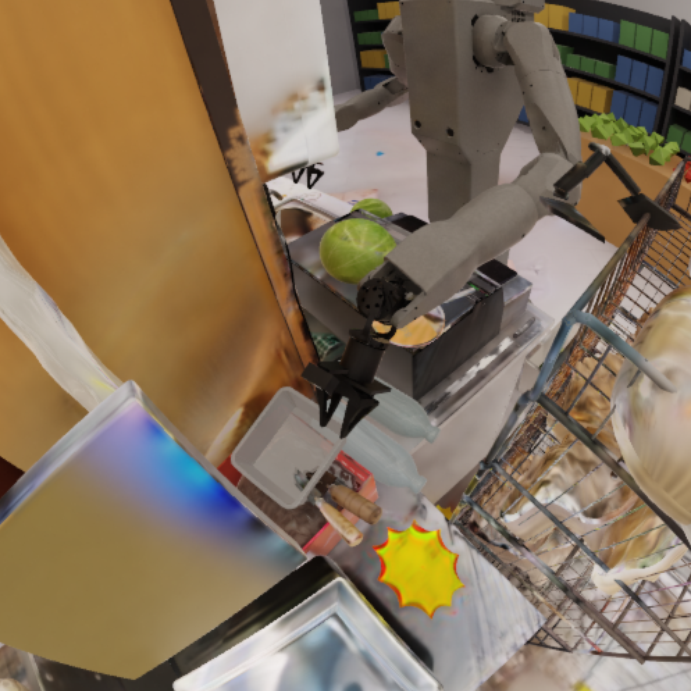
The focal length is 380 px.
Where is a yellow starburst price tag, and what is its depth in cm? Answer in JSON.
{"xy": [424, 572], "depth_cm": 63.9}
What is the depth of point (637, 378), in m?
0.203
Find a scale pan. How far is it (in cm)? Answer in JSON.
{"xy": [364, 688], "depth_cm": 43.6}
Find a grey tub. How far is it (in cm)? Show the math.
Location: (274, 433)
Opposite edges: (253, 422), (325, 472)
Span in pixels = sqrt((325 - 253)^2 + (472 - 422)^2) = 88 px
Actual span ≈ 15.8 cm
Distance from the camera = focal length * actual span / span in pixels = 380 * 15.8 / 88 = 68.2 cm
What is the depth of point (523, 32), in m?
0.510
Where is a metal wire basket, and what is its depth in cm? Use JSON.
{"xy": [652, 216], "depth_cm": 28.7}
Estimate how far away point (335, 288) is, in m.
0.786
